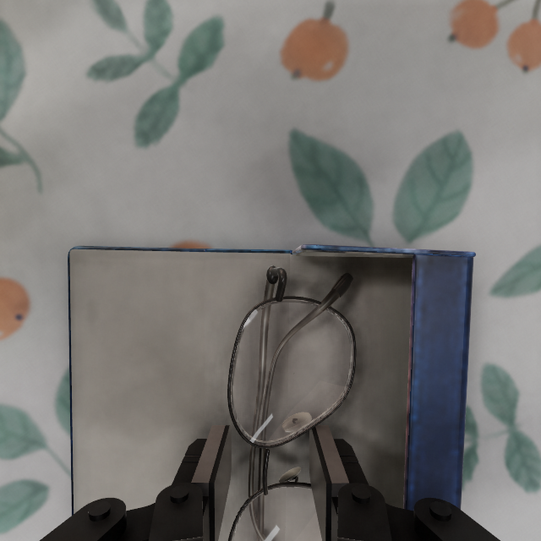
true distance the spot at pixel (368, 454) to the eyeglasses seen at (279, 324): 70 millimeters
the spot at pixel (182, 95) camera depth: 142 millimeters
depth to the eyeglasses seen at (279, 324): 125 millimeters
spatial distance the spot at pixel (435, 69) to the spot at pixel (527, 95): 38 millimeters
the spot at pixel (175, 308) depth value: 144 millimeters
measured depth of the spot at pixel (435, 69): 143 millimeters
the spot at pixel (472, 376) camera distance: 149 millimeters
